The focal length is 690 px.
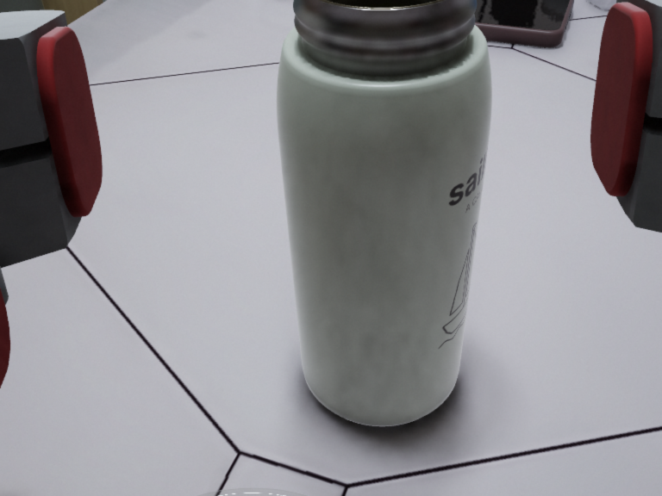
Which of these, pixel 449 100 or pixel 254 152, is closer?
pixel 449 100

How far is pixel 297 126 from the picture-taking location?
0.630ft

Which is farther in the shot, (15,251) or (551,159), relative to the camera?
(551,159)

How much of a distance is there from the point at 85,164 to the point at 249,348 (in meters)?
0.188

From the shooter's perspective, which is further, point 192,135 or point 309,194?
point 192,135

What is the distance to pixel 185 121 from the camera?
1.491ft

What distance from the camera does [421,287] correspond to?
218 mm

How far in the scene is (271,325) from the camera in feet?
1.023

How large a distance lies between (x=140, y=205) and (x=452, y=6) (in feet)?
0.839

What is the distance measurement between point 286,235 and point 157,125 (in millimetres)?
150

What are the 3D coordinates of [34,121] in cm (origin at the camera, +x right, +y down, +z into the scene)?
(-4.5, -1.9, 10.5)

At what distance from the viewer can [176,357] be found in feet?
0.981

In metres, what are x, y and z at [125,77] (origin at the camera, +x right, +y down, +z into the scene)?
(-0.152, -0.126, 0.507)

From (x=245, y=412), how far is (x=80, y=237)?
15.2 cm

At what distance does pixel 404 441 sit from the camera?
26.3cm

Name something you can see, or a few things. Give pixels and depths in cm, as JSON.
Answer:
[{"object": "insulated bottle", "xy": [380, 346], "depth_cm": 23.3}]

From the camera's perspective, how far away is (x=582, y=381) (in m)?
0.281

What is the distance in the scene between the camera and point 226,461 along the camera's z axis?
0.259 meters
